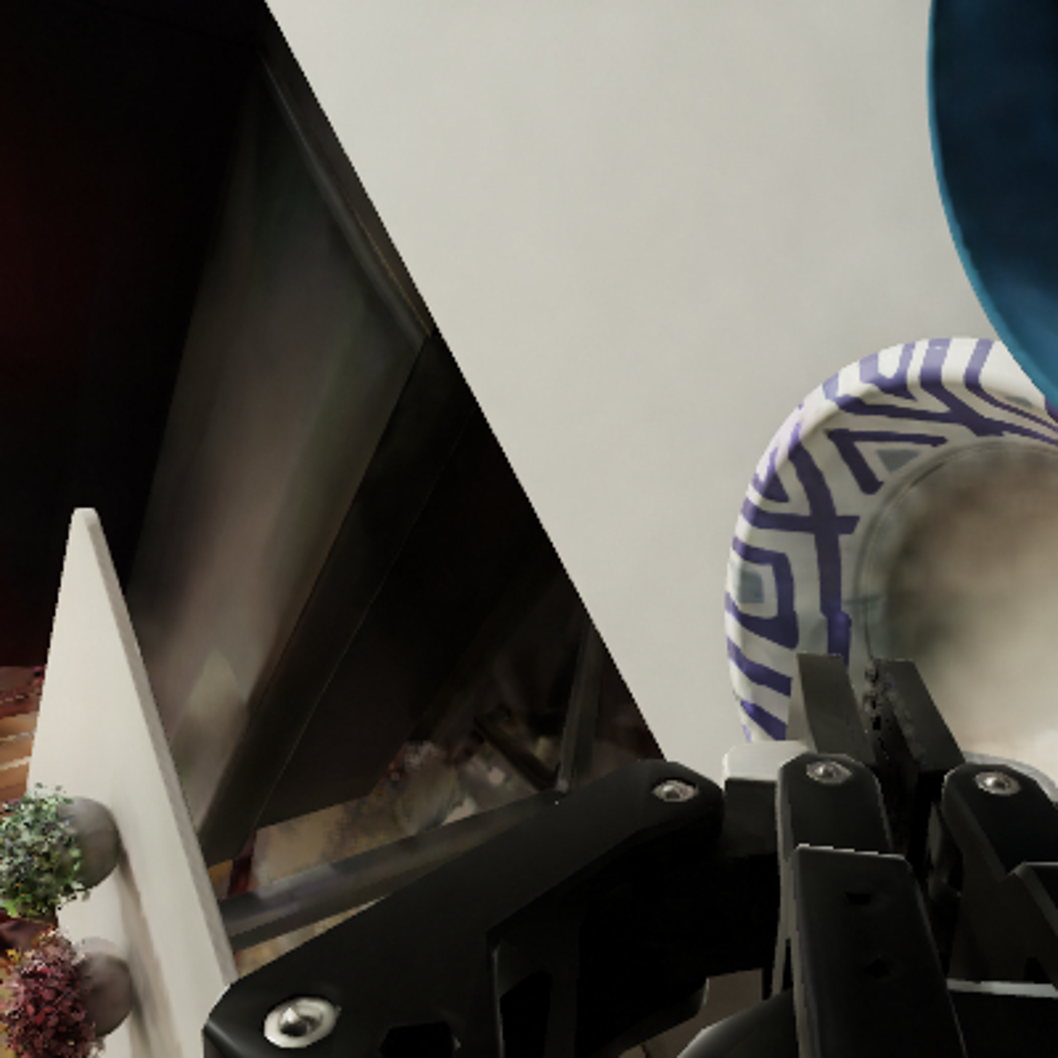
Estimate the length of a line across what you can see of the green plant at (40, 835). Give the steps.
Actual size ≈ 12.8 cm
Edges: (23, 793), (68, 905)
Size in the image = √((68 - 23)² + (905 - 793)²) = 121 px
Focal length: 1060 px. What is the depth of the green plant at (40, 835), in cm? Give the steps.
Depth = focal length · actual size / size in the image = 1060 · 12.8 / 121 = 112.1 cm
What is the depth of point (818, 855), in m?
0.100
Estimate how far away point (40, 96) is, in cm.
119.2
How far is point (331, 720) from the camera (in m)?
1.807
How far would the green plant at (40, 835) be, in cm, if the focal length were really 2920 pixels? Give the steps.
Depth = focal length · actual size / size in the image = 2920 · 12.8 / 121 = 308.9 cm
